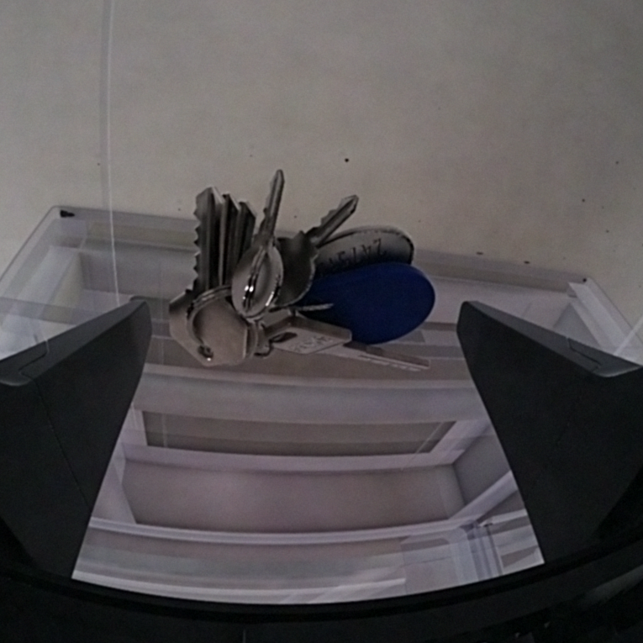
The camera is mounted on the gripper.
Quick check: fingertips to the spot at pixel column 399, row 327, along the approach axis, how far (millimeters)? 6 millimetres
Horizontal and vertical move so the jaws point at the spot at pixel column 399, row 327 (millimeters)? 28 millimetres right, 6 millimetres down
